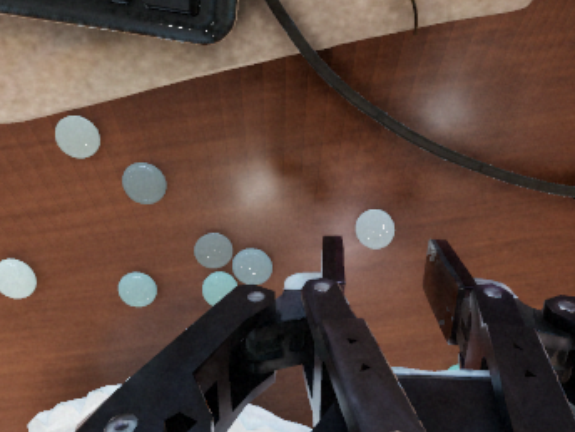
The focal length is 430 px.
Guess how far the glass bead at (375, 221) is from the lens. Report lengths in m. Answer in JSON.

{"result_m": 0.203}

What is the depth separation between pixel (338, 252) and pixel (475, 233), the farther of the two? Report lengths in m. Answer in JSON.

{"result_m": 0.059}

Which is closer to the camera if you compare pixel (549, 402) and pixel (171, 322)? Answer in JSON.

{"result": "pixel (549, 402)"}

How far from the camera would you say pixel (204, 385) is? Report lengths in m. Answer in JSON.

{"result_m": 0.094}

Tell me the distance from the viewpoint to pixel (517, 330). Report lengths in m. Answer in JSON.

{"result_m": 0.097}

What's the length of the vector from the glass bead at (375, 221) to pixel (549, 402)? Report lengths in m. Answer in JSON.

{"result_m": 0.130}

